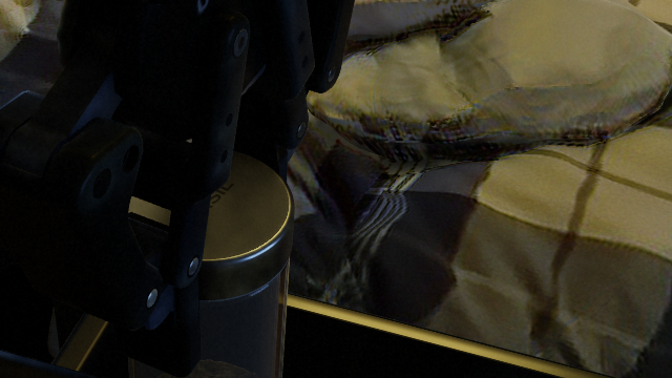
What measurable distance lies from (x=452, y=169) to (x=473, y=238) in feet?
0.284

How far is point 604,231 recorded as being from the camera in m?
1.028

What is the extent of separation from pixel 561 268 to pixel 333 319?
53.3 centimetres

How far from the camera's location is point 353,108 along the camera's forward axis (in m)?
1.088

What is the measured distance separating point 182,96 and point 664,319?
0.760 metres

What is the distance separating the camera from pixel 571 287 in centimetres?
100.1

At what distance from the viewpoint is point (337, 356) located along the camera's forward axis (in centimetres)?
52.2

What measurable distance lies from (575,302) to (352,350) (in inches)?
19.91

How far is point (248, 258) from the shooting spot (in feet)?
1.071

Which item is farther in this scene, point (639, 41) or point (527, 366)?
point (639, 41)

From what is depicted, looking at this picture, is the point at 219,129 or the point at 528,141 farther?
the point at 528,141

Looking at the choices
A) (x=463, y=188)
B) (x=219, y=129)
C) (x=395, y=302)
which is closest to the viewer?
(x=219, y=129)

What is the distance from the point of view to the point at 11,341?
1234mm

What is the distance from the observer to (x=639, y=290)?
3.269ft

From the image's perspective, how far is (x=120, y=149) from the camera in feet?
0.843

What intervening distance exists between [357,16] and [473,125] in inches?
5.51

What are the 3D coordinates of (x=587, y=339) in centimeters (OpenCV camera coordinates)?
(18.3, 11.0, 97.8)

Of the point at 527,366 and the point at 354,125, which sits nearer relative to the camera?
the point at 527,366

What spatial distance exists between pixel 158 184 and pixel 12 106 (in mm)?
46

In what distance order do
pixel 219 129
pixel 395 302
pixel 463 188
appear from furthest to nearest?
pixel 463 188
pixel 395 302
pixel 219 129

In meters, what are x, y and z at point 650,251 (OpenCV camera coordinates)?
(0.236, 0.047, 1.011)

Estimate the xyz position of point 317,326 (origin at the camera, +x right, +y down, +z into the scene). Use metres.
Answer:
(-0.007, 0.052, 0.515)

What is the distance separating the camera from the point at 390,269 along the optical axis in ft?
3.261
